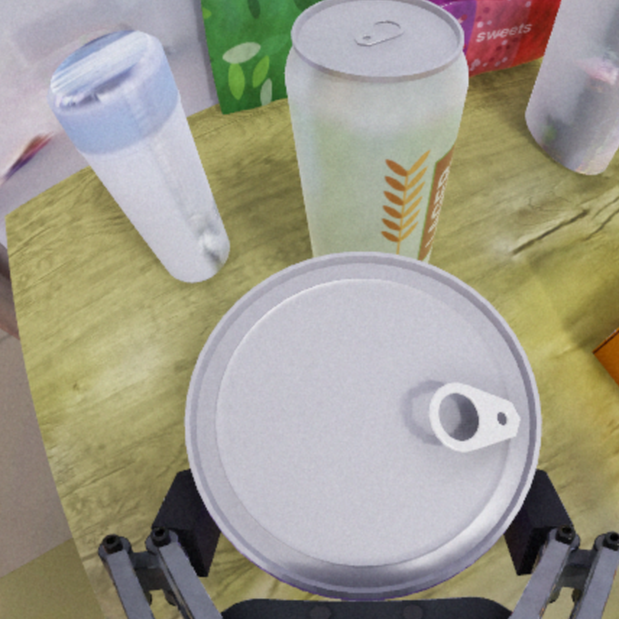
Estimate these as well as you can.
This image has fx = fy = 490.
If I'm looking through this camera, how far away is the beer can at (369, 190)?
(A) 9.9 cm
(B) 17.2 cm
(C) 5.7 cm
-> B
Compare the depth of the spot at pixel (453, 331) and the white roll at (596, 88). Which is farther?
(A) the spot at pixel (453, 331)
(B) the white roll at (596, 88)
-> B
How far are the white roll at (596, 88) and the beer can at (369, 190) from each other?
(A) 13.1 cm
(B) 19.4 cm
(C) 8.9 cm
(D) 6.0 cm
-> B
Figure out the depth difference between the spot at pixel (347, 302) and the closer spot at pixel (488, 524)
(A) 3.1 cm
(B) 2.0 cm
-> A
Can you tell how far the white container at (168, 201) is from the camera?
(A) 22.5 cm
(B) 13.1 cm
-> A
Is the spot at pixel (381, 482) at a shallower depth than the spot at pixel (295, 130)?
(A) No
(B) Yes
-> B
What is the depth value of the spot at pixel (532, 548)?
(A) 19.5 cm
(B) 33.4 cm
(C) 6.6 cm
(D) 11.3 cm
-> D
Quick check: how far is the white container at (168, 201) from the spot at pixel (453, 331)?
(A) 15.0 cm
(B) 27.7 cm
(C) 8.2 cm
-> A
